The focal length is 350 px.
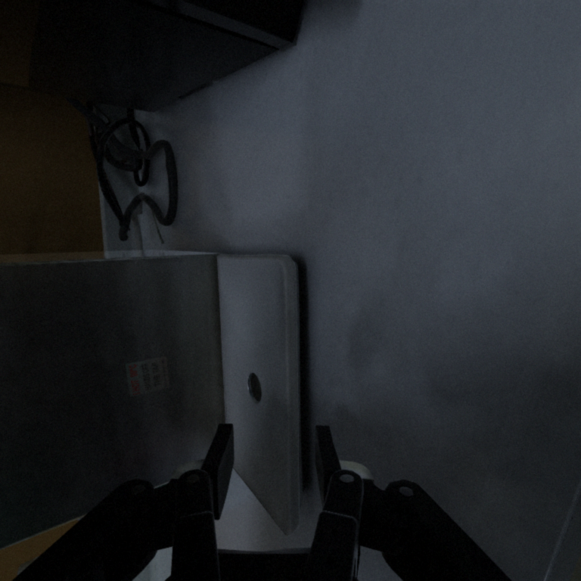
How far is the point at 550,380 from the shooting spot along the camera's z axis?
0.381 ft

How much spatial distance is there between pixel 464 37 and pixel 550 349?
114 millimetres

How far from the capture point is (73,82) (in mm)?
321

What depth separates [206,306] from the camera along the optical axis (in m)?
0.279

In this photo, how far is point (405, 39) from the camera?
0.482 ft

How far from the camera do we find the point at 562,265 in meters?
0.110

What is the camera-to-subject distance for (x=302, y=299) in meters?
0.225

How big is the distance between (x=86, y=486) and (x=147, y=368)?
87 mm

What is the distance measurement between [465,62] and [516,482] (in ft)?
0.506

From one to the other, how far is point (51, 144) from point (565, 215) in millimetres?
607

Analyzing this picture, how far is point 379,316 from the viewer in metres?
0.174

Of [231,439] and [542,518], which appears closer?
[542,518]

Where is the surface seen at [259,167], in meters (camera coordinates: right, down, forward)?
(-0.022, -0.088, 0.252)

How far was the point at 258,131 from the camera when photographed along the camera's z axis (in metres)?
0.248

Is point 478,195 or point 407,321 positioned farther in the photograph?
point 407,321

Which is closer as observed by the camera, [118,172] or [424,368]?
[424,368]

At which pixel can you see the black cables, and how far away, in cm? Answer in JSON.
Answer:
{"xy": [105, 184], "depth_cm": 40.5}

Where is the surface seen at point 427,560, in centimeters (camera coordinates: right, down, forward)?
(4.5, 8.9, 11.5)
